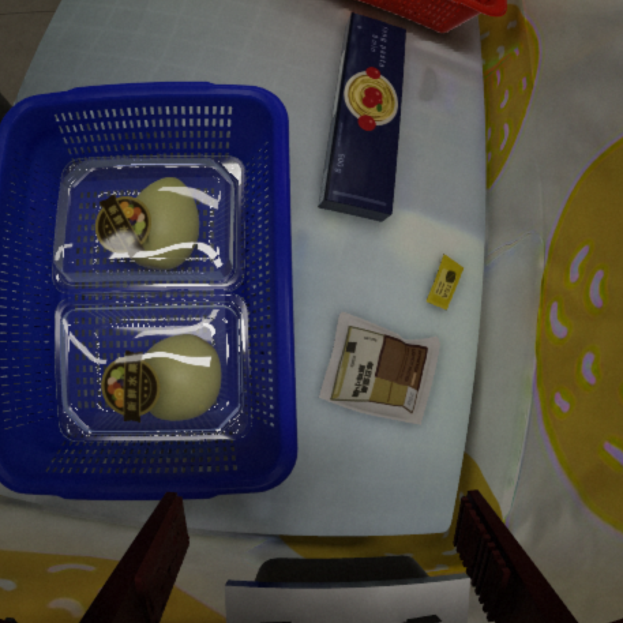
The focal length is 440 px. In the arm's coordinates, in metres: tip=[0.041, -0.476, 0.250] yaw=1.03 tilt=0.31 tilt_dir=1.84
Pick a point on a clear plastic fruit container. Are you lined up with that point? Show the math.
Clear plastic fruit container: pixel (205, 357)
Going straight down, the gripper lands at: (253, 411)
Error right in the image ~ -0.043 m
Error up in the image ~ 0.050 m
Image right, in the arm's axes = (cos(yaw), sin(yaw)) = (cos(1.03), sin(1.03)) = (0.515, 0.857)
Image up, in the arm's axes = (-sin(yaw), cos(yaw)) = (-0.857, 0.515)
Move = error right * image right + error up * image up = -0.043 * (0.515, 0.857) + 0.050 * (-0.857, 0.515) = (-0.065, -0.011) m
New position = tip + move = (0.041, -0.476) + (-0.065, -0.011) = (-0.024, -0.487) m
Distance to move = sqrt((-0.065)**2 + (-0.011)**2) = 0.066 m
Lined up (within 0.02 m)? 0.066 >= 0.02, so no
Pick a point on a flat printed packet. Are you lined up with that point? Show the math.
Flat printed packet: pixel (370, 378)
Going straight down, the gripper lands at: (253, 411)
Error right in the image ~ 0.123 m
Error up in the image ~ 0.026 m
Image right, in the arm's axes = (cos(yaw), sin(yaw)) = (cos(1.03), sin(1.03)) = (0.515, 0.857)
Image up, in the arm's axes = (-sin(yaw), cos(yaw)) = (-0.857, 0.515)
Move = error right * image right + error up * image up = 0.123 * (0.515, 0.857) + 0.026 * (-0.857, 0.515) = (0.041, 0.119) m
New position = tip + move = (0.041, -0.476) + (0.041, 0.119) = (0.082, -0.357) m
Distance to move = sqrt(0.041**2 + 0.119**2) = 0.126 m
Lined up (within 0.02 m)? 0.126 >= 0.02, so no
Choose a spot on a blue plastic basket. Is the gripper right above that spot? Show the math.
Blue plastic basket: pixel (23, 164)
Going straight down, the gripper lands at: (253, 411)
Error right in the image ~ -0.225 m
Error up in the image ~ 0.224 m
Image right, in the arm's axes = (cos(yaw), sin(yaw)) = (cos(1.03), sin(1.03)) = (0.515, 0.857)
Image up, in the arm's axes = (-sin(yaw), cos(yaw)) = (-0.857, 0.515)
Move = error right * image right + error up * image up = -0.225 * (0.515, 0.857) + 0.224 * (-0.857, 0.515) = (-0.308, -0.077) m
New position = tip + move = (0.041, -0.476) + (-0.308, -0.077) = (-0.267, -0.553) m
Distance to move = sqrt((-0.308)**2 + (-0.077)**2) = 0.317 m
Lined up (within 0.02 m)? 0.317 >= 0.02, so no
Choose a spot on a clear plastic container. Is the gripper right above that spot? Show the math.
Clear plastic container: pixel (177, 199)
Going straight down, the gripper lands at: (253, 411)
Error right in the image ~ -0.072 m
Error up in the image ~ 0.186 m
Image right, in the arm's axes = (cos(yaw), sin(yaw)) = (cos(1.03), sin(1.03)) = (0.515, 0.857)
Image up, in the arm's axes = (-sin(yaw), cos(yaw)) = (-0.857, 0.515)
Move = error right * image right + error up * image up = -0.072 * (0.515, 0.857) + 0.186 * (-0.857, 0.515) = (-0.196, 0.034) m
New position = tip + move = (0.041, -0.476) + (-0.196, 0.034) = (-0.155, -0.442) m
Distance to move = sqrt((-0.196)**2 + 0.034**2) = 0.199 m
Lined up (within 0.02 m)? 0.199 >= 0.02, so no
